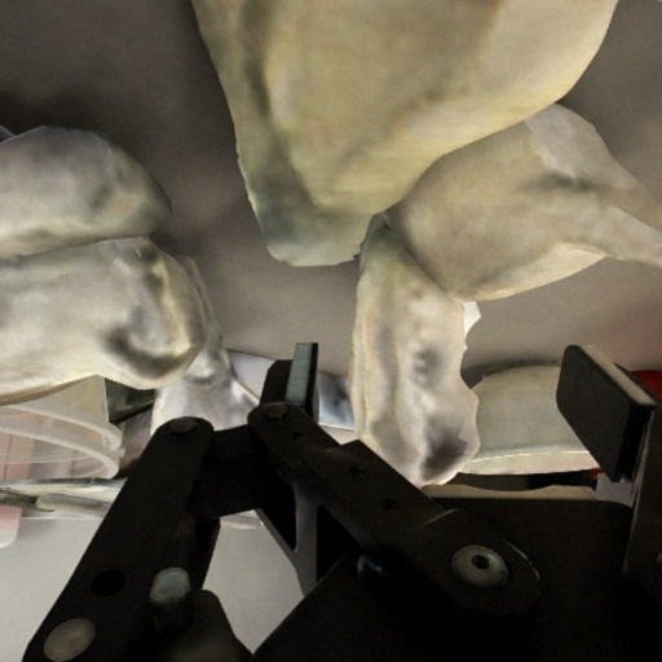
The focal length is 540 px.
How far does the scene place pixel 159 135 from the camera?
17.5 cm

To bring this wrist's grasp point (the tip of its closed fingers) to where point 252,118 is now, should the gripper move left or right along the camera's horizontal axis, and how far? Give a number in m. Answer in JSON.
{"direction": "left", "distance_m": 0.052}

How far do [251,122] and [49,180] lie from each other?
56mm

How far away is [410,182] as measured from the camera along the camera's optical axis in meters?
0.152

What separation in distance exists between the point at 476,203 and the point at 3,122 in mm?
148

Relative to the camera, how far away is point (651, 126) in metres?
0.175

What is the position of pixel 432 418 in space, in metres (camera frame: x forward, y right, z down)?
(0.177, 0.033, 0.029)

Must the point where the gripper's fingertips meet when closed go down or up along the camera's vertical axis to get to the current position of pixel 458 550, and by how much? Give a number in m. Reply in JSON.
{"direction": "down", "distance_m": 0.019}

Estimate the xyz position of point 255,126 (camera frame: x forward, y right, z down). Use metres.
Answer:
(0.142, -0.020, -0.054)

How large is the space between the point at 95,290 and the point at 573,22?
146 millimetres

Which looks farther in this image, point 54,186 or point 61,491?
point 61,491

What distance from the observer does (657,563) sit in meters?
0.068

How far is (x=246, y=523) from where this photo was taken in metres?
0.440

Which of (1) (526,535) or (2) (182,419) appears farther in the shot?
(2) (182,419)

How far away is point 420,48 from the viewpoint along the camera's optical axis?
10.0 centimetres

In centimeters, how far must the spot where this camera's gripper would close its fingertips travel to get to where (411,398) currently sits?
1.7

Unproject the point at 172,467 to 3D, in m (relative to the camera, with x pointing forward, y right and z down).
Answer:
(0.097, -0.029, 0.025)

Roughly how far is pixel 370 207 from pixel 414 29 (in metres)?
0.062

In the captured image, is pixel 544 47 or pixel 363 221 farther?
pixel 363 221

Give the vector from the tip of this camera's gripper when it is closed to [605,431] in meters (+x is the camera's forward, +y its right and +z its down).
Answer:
(-0.035, 0.036, 0.016)

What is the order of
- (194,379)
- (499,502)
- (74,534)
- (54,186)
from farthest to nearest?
(74,534) > (194,379) > (54,186) > (499,502)

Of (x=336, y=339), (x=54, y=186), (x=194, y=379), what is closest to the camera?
(x=54, y=186)

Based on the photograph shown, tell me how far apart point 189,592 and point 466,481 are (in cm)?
46.9

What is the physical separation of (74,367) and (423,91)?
14.9 centimetres

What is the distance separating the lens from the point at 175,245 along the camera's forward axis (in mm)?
240

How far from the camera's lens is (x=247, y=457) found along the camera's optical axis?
0.109 metres

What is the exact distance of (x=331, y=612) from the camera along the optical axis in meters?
0.071
